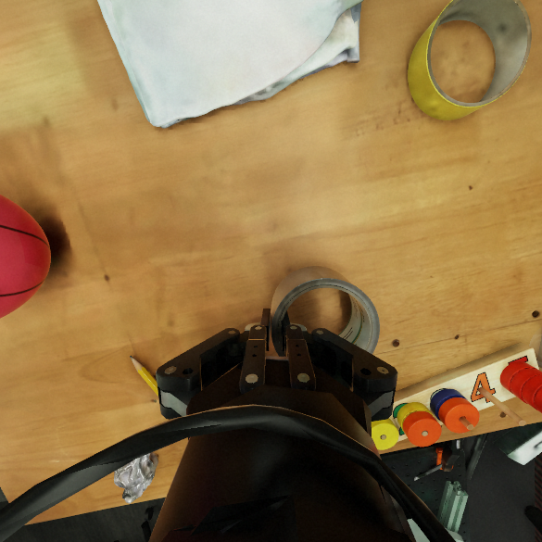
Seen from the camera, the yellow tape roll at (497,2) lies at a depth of 0.16 m.
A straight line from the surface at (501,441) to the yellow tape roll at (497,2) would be 0.66 m long.
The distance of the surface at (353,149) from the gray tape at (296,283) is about 0.14 m.
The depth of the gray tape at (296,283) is 0.19 m.
